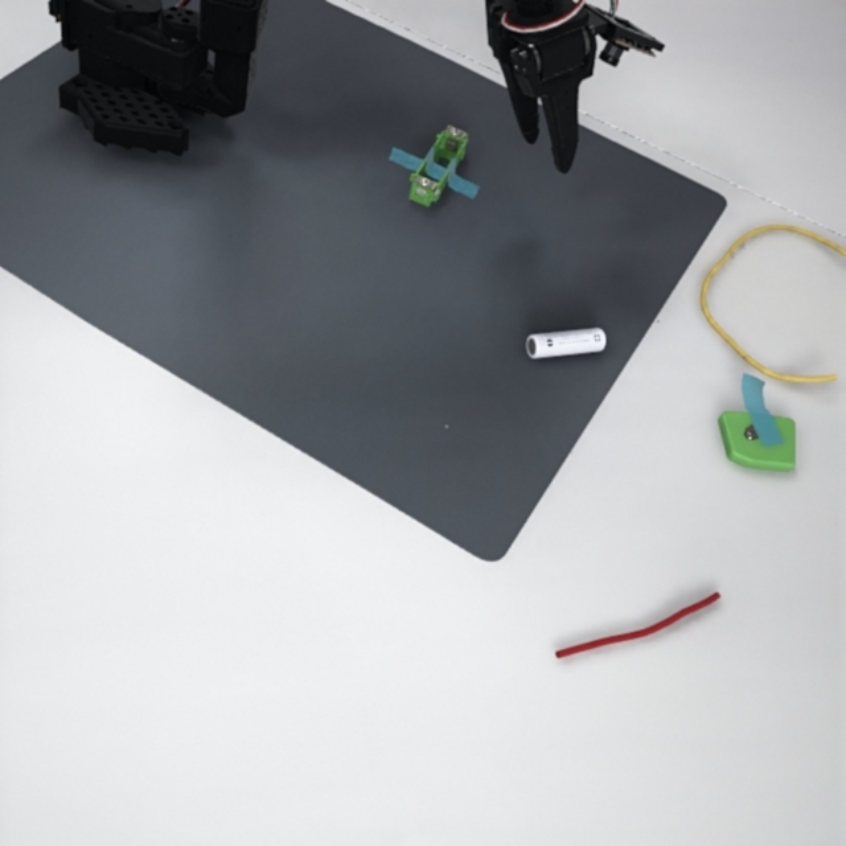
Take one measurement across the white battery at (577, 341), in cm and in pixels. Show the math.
True span ≈ 5.1 cm
Edge pixels: (526, 347), (605, 338)
Apparent span = √((605 - 526)² + (347 - 338)²) = 80 px
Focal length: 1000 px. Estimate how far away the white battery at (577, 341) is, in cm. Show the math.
Distance = focal length × true span / apparent span = 1000 × 5.1 / 80 = 63.8 cm
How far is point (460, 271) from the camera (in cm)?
65.4
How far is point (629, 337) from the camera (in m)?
0.65
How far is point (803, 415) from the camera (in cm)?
64.2
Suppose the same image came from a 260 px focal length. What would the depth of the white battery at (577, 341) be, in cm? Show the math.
Distance = focal length × true span / apparent span = 260 × 5.1 / 80 = 16.6 cm
